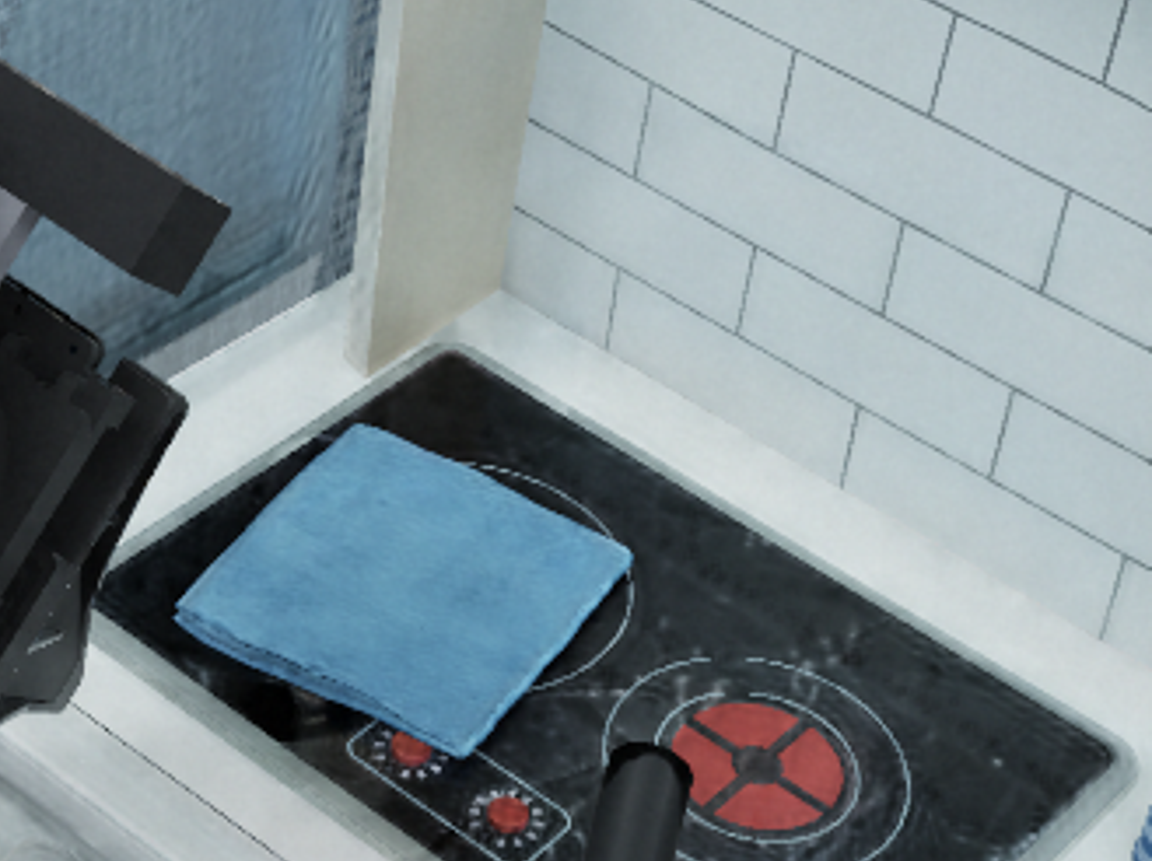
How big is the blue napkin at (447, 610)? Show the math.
True span: about 10.4 cm
Edges: (259, 516), (549, 661)
Apparent span = sqrt((549 - 259)^2 + (661 - 516)^2) = 324 px
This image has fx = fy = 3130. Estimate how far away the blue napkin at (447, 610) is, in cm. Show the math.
Distance from the camera = focal length * true span / apparent span = 3130 * 10.4 / 324 = 100.5 cm
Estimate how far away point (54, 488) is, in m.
0.77
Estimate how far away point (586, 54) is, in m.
1.03
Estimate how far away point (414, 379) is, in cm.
105.7
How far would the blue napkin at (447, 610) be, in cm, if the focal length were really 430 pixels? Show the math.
Distance from the camera = focal length * true span / apparent span = 430 * 10.4 / 324 = 13.8 cm
